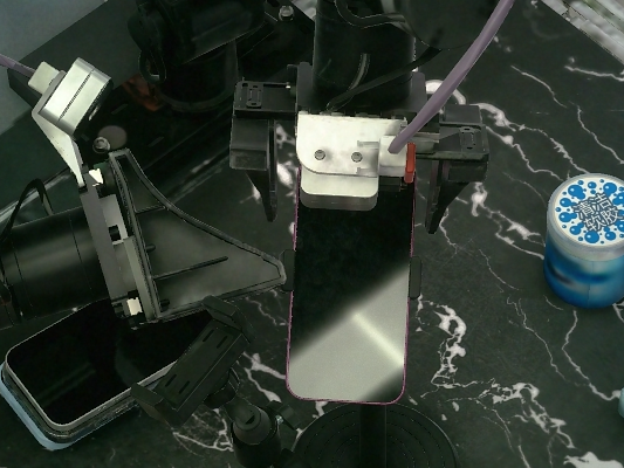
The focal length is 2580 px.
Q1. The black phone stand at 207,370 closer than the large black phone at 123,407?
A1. Yes.

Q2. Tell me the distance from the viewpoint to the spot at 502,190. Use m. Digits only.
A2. 1.81

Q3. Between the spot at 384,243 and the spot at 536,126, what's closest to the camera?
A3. spot at 384,243

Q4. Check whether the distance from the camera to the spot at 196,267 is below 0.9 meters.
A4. No.

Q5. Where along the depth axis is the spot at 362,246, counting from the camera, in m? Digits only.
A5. 1.54

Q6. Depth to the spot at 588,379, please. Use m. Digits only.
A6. 1.72

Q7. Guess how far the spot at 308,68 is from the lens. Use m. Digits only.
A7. 1.49

